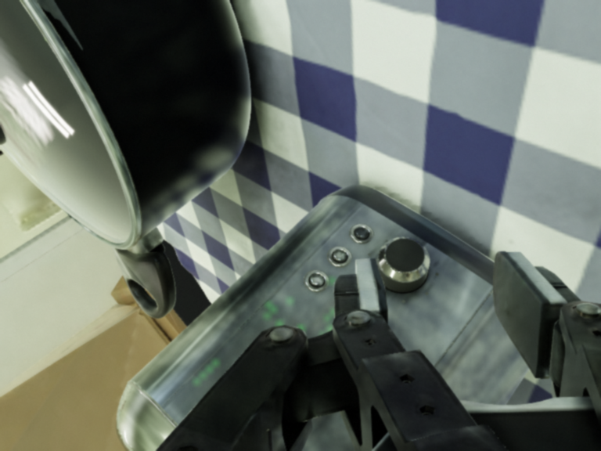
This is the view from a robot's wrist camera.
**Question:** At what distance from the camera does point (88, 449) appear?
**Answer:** Roughly 85.8 cm.

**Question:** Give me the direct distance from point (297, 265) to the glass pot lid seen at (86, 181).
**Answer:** About 12.4 cm apart.

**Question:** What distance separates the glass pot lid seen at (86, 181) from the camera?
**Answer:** Around 28.2 cm.

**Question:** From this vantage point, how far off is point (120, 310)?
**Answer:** Point (120, 310) sits about 104.5 cm away.

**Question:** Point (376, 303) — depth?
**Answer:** Its depth is about 13.4 cm.

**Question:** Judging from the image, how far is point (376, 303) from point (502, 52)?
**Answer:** Approximately 12.7 cm.

